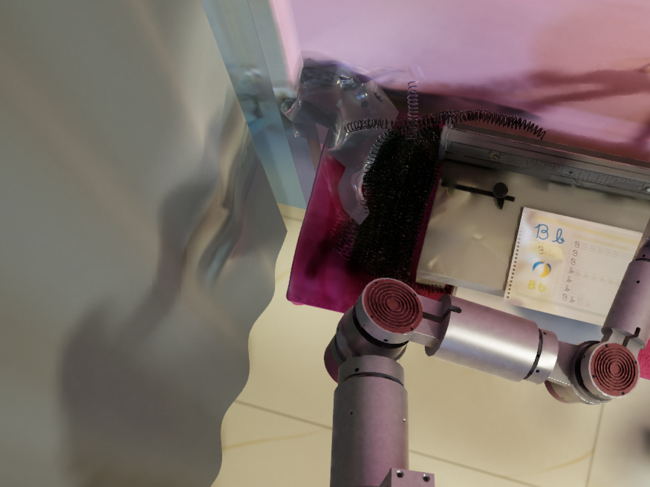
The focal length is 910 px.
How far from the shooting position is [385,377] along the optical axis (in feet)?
3.33

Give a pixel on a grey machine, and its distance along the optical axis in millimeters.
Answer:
[461,218], 1338 millimeters

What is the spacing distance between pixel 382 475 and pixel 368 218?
56.2 cm

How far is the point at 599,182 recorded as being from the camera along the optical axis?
1295mm

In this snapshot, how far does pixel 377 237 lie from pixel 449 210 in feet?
0.38

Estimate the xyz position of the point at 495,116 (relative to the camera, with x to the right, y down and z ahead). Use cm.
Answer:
(25.2, -18.9, 135.1)

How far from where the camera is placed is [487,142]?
129.2cm

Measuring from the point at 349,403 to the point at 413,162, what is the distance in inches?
20.46

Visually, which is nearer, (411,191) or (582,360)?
(582,360)

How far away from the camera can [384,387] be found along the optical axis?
0.96 meters

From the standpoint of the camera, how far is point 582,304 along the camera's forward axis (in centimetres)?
127.9

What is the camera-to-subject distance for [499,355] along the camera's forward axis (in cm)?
99.0

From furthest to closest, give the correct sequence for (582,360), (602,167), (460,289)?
(460,289) > (602,167) > (582,360)

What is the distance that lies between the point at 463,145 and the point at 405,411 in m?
0.48

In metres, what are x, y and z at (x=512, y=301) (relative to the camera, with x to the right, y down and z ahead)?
(0.266, 0.081, 1.288)

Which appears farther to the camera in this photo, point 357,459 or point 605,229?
point 605,229

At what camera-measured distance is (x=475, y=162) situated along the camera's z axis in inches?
53.37

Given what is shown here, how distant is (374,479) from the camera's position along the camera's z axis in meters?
0.89
